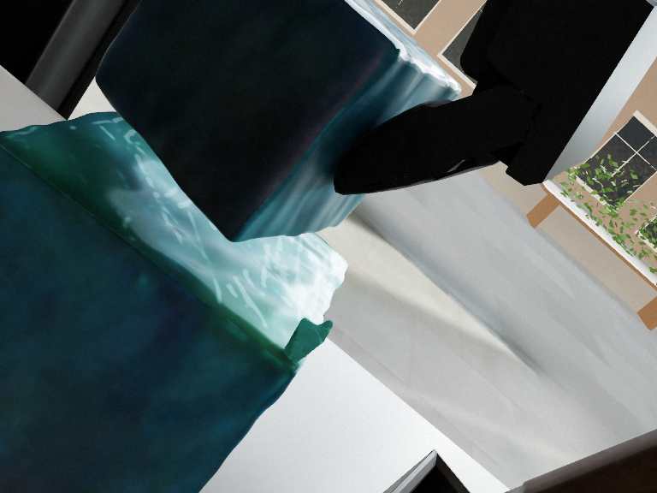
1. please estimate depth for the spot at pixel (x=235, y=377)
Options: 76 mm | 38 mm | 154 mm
154 mm
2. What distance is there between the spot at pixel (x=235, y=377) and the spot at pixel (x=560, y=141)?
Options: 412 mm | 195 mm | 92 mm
92 mm
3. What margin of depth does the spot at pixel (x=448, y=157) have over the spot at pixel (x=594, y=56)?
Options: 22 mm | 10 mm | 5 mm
22 mm
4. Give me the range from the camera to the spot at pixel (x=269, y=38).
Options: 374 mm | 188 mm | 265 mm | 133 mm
133 mm
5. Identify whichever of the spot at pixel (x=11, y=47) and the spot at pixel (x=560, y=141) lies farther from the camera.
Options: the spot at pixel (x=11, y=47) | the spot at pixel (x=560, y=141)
the spot at pixel (x=11, y=47)
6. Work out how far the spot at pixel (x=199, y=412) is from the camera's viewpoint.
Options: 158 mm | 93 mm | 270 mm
158 mm
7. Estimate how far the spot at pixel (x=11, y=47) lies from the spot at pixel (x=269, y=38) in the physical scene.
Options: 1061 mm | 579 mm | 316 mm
316 mm
